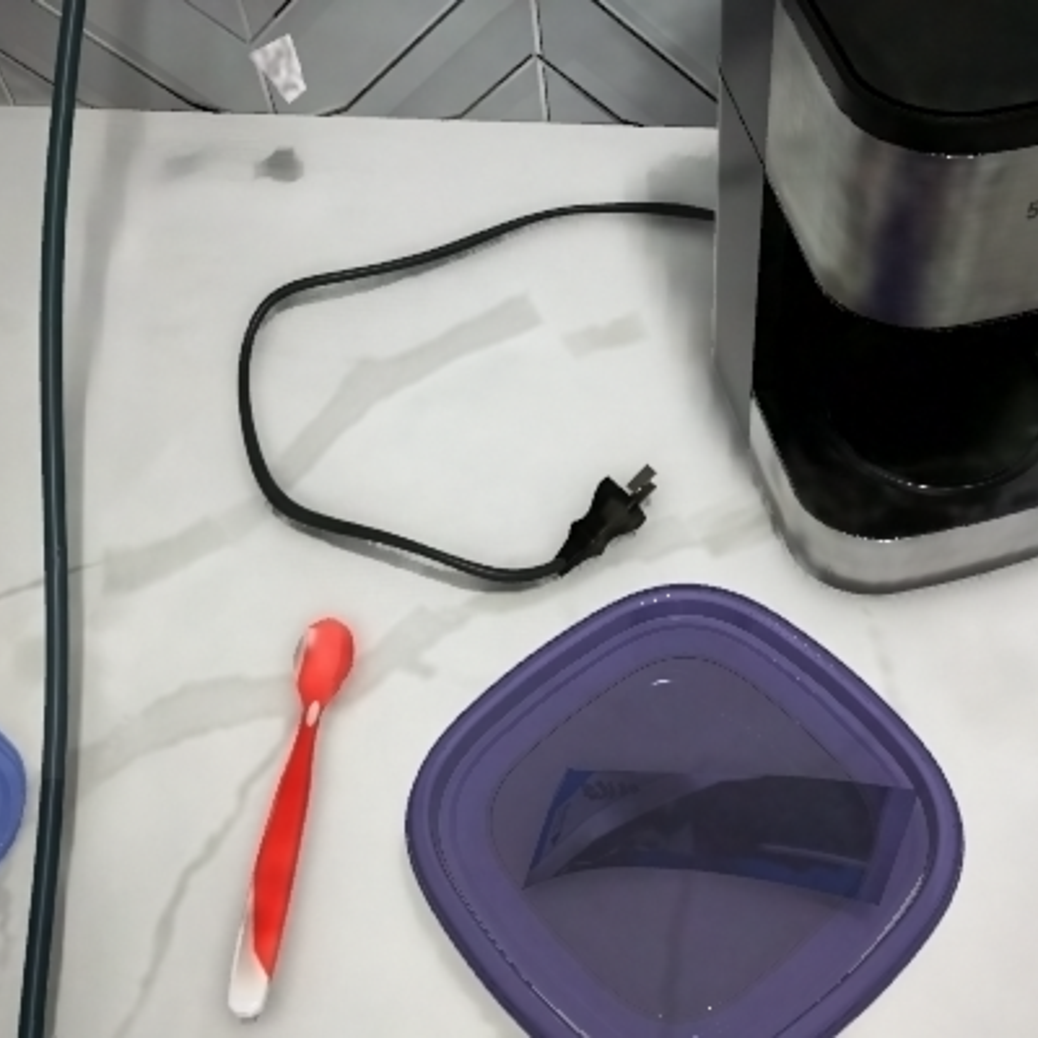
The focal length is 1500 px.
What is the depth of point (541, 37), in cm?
74.5
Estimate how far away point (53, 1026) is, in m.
0.548
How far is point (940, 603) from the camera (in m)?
0.616
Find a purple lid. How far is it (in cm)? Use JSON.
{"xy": [564, 860], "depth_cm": 52.0}
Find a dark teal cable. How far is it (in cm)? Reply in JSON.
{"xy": [53, 647], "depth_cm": 55.6}
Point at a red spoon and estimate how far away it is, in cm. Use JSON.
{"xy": [268, 912], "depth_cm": 55.6}
